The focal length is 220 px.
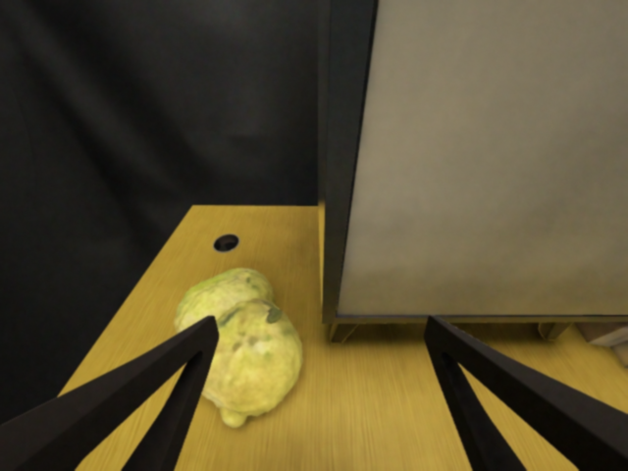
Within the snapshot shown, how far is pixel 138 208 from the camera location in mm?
702

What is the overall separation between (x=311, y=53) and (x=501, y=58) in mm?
567

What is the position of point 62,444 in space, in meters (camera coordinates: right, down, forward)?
(-0.050, 0.042, 0.044)

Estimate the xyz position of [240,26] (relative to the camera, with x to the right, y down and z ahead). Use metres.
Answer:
(-0.169, -0.483, 0.508)

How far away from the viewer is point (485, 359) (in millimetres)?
68

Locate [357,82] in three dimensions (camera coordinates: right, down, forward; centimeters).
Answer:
(1.9, -6.6, 9.6)

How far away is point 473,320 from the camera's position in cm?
26.1

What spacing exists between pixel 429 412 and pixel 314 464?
0.163m

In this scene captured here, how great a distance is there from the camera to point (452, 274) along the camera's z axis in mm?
199

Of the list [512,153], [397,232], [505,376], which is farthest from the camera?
[397,232]

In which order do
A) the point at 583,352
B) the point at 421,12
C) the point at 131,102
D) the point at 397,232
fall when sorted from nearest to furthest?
the point at 421,12
the point at 397,232
the point at 583,352
the point at 131,102

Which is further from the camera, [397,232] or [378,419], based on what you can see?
[378,419]

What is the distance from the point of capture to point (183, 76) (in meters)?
0.569

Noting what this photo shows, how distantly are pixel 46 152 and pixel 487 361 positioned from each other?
0.874 metres

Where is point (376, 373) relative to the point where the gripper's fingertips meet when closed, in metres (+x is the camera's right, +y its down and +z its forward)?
(0.091, 0.165, 0.227)

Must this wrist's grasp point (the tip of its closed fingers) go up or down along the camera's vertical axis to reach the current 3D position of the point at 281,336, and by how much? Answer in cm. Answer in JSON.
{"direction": "down", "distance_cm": 9.0}

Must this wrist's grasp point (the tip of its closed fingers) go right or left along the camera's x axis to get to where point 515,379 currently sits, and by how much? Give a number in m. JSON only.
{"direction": "right", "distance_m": 0.050}

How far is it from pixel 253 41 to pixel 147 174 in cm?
48.9

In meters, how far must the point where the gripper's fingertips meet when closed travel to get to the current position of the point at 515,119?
0.138

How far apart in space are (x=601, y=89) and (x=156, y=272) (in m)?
0.611

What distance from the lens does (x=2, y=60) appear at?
0.460m

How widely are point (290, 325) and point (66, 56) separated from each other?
31.01 inches

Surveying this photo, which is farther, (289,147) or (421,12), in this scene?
(289,147)

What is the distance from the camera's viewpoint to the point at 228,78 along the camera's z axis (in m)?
0.575

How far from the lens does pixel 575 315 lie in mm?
256

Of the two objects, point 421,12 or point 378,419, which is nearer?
point 421,12

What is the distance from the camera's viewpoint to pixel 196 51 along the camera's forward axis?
0.541 meters
